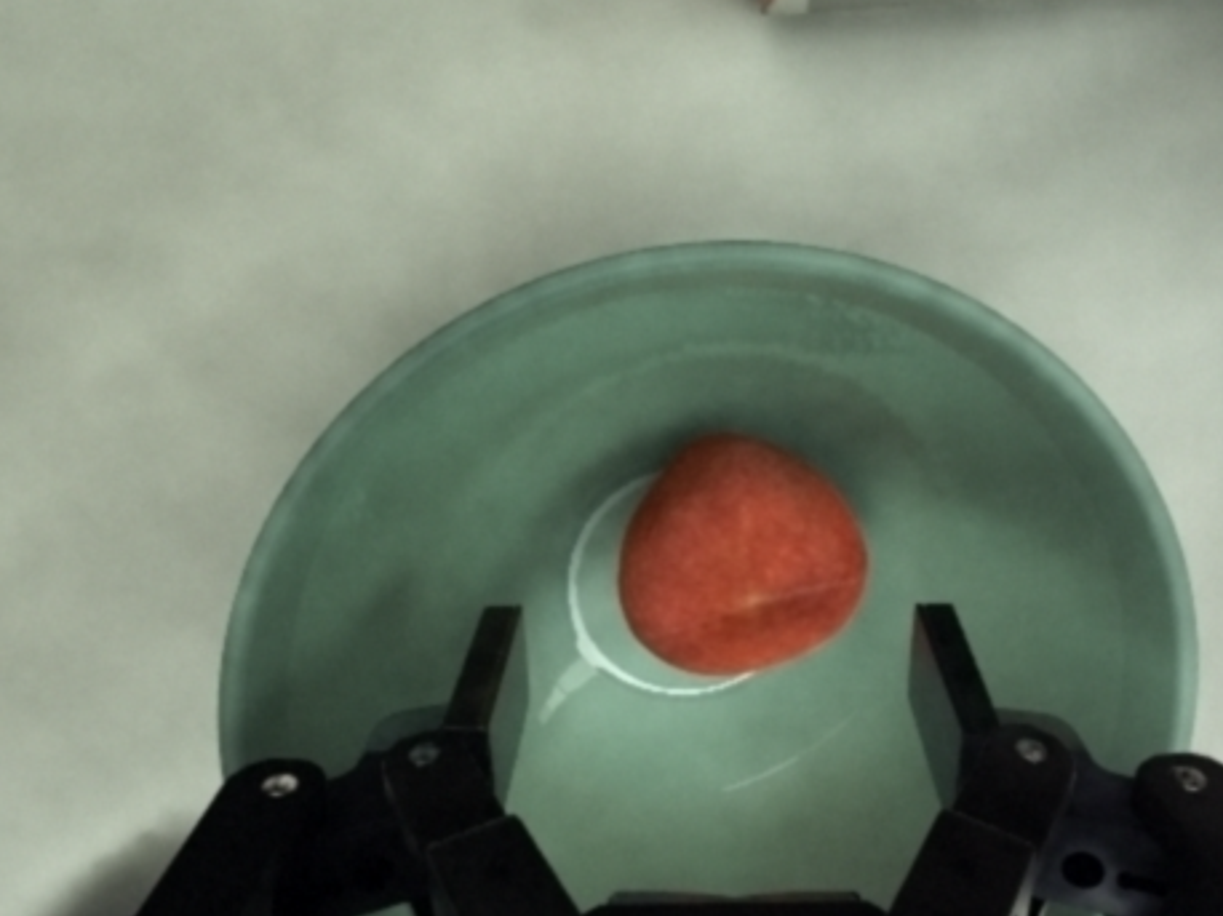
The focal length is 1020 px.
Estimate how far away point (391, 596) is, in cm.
20.8
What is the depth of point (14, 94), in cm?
21.9
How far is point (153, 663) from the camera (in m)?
0.251
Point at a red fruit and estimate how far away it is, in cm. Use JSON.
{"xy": [741, 543], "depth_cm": 20.0}
